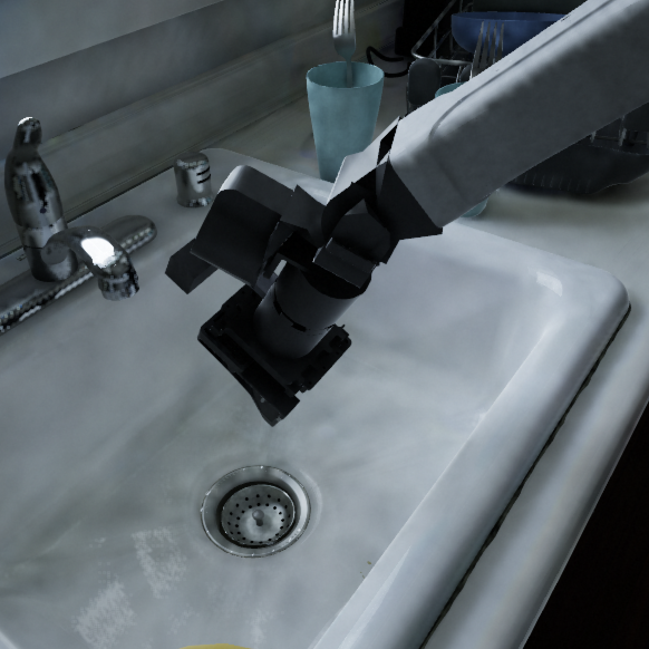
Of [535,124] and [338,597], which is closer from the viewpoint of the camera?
[535,124]

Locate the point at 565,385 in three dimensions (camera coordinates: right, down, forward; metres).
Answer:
(0.192, 0.049, 0.541)

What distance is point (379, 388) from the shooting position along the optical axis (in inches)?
31.83

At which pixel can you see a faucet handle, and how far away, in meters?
(25, 187), 0.579 meters

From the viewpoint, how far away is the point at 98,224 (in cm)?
74.6

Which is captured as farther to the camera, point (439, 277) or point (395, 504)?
point (439, 277)

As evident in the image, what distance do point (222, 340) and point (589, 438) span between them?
297 mm

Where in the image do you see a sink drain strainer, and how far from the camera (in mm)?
[268, 510], 722 mm

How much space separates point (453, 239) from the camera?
715 mm

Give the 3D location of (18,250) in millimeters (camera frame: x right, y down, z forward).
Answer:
(-329, -80, 698)

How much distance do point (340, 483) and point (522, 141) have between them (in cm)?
44.0

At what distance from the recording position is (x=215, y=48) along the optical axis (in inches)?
36.54

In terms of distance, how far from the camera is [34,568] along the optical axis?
0.61 m

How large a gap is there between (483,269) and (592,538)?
1.04m

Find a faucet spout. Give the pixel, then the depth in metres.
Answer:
(104, 258), 0.421 metres

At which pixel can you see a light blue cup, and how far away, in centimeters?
(355, 126), 77.2 centimeters

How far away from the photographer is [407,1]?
1159 millimetres

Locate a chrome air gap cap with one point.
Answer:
(196, 183)

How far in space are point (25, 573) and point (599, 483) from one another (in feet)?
1.68

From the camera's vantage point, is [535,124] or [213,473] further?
[213,473]

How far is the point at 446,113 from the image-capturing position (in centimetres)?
37.9

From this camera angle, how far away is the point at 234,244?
1.466 feet
